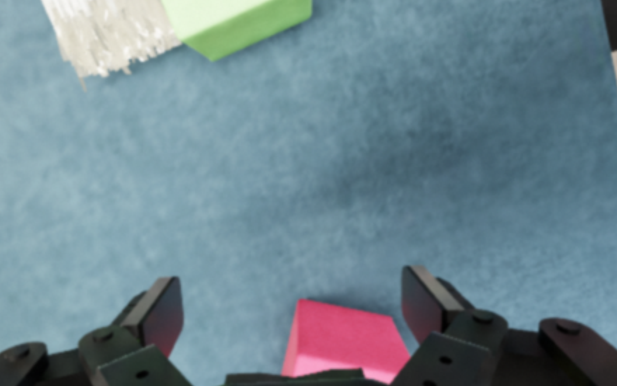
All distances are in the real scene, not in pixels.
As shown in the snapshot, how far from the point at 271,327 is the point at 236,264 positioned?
0.181ft

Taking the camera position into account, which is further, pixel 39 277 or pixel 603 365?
pixel 39 277

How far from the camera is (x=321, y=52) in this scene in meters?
0.242

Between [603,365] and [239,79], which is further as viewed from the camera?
[239,79]

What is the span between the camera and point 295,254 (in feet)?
0.878

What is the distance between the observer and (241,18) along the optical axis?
18.1cm

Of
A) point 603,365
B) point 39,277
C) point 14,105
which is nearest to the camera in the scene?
point 603,365

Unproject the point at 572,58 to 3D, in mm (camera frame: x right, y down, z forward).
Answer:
(168, -86, 248)

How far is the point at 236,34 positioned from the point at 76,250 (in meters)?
0.191

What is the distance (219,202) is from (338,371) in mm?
190

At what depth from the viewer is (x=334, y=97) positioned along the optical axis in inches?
9.76

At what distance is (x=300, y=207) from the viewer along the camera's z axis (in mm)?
261

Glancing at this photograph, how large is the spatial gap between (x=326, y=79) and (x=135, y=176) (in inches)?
5.73

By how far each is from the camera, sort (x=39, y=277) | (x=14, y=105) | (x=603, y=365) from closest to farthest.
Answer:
(x=603, y=365)
(x=14, y=105)
(x=39, y=277)

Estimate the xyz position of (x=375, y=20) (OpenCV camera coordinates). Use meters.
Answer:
(0.042, -0.109, 0.240)

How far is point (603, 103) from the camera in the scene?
0.833ft

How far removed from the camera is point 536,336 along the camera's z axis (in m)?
0.103

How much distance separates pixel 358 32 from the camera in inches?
9.49

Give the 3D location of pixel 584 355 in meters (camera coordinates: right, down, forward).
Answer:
(0.061, 0.036, 0.087)

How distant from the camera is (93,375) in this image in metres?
0.083

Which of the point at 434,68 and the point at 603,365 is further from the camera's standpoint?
the point at 434,68

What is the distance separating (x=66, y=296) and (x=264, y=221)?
0.522 ft

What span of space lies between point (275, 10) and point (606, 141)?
0.759 ft
